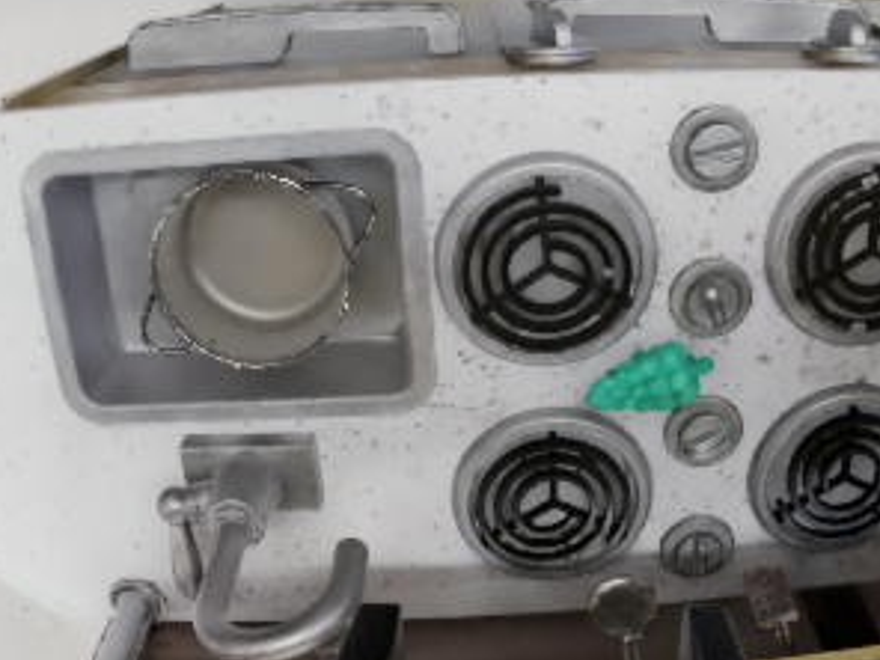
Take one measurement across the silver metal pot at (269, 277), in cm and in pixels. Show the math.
Real span ≈ 13.1 cm
Edges: (154, 236), (350, 299)
Span in pixels = √((350 - 154)² + (299 - 236)²) = 206 px
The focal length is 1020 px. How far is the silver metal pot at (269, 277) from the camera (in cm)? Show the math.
Distance from the camera = focal length × real span / span in pixels = 1020 × 13.1 / 206 = 64.9 cm
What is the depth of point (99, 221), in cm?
64.6
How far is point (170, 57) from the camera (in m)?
0.673
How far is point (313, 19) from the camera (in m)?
0.672
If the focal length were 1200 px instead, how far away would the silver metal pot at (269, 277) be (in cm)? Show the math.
Distance from the camera = focal length × real span / span in pixels = 1200 × 13.1 / 206 = 76.3 cm
